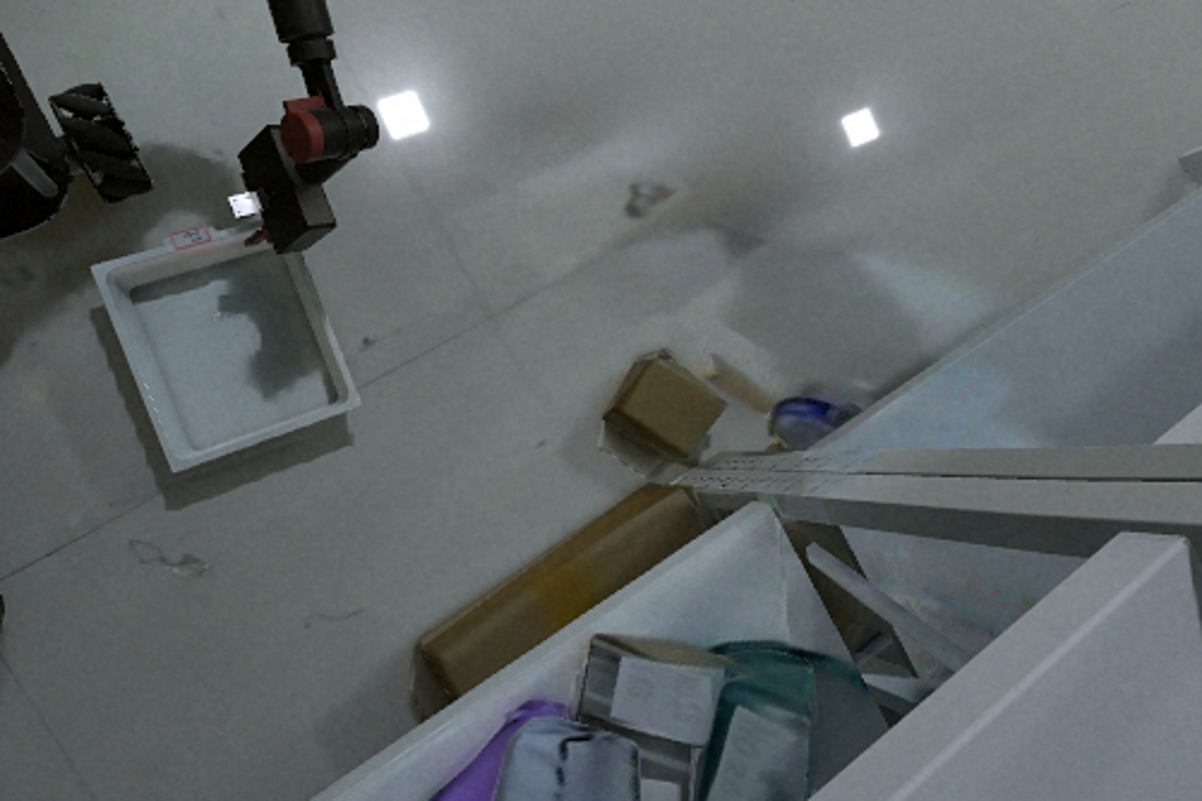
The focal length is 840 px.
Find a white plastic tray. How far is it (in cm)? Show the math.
Pixel: (188, 399)
Edges: (184, 230), (267, 438)
Apparent size = sqrt((267 - 184)**2 + (438 - 230)**2) = 224 px
Real size ~ 30.4 cm
Distance from the camera = focal length * real size / apparent size = 840 * 30.4 / 224 = 114.0 cm
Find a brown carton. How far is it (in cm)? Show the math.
Pixel: (687, 691)
Edges: (642, 735), (660, 647)
Apparent size = sqrt((660 - 642)**2 + (735 - 647)**2) = 90 px
Real size ~ 9.5 cm
Distance from the camera = focal length * real size / apparent size = 840 * 9.5 / 90 = 88.7 cm
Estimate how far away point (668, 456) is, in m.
1.407
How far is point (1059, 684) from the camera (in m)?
0.508
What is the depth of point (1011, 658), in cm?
52.8
